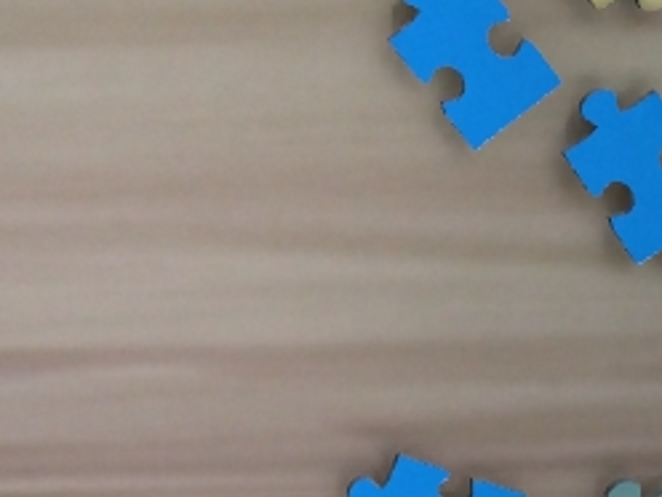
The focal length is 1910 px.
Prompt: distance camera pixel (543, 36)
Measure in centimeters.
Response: 27.2 cm.

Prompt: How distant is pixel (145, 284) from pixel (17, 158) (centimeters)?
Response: 2.6 cm.

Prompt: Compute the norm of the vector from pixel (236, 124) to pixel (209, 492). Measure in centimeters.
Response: 5.6 cm.

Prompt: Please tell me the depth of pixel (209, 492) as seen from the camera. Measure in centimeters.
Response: 28.4 cm.

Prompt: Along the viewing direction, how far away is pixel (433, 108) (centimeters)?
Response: 27.3 cm.

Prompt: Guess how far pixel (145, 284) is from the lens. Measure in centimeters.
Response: 27.3 cm.

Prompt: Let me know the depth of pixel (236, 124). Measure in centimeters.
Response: 26.9 cm.

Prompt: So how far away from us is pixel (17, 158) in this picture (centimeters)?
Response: 26.6 cm.

